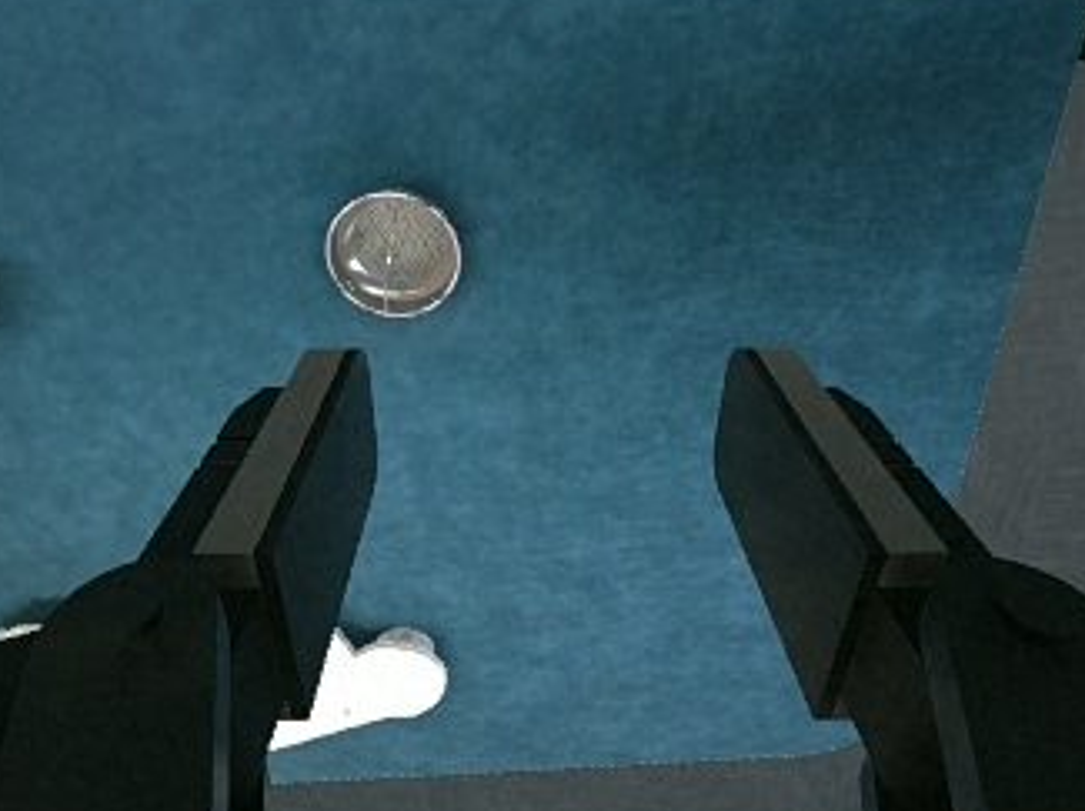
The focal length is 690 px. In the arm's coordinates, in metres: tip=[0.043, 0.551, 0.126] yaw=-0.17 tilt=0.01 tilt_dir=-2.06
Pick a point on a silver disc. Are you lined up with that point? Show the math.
Silver disc: pixel (408, 251)
Going straight down, the gripper lands at: (525, 122)
Gap right in the image ≈ -0.046 m
Gap up in the image ≈ -0.051 m
Image right, in the arm's axes = (cos(yaw), sin(yaw)) = (cos(-0.17), sin(-0.17)) = (0.986, -0.169)
Image up, in the arm's axes = (-sin(yaw), cos(yaw)) = (0.169, 0.986)
Move = gap right × image right + gap up × image up = -0.046 × (0.986, -0.169) + (-0.051) × (0.169, 0.986) = (-0.054, -0.043) m
New position = tip + move = (0.043, 0.551) + (-0.054, -0.043) = (-0.011, 0.508) m
Length of the move = √((-0.054)² + (-0.043)²) = 0.069 m
Lined up (within 0.02 m)? 0.069 ≥ 0.02, so no
